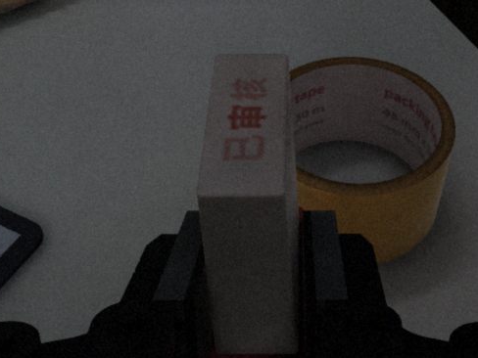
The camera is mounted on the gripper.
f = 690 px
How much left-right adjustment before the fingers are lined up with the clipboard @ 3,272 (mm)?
left: 121 mm
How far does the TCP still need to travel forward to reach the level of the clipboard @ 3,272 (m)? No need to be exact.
about 0.14 m
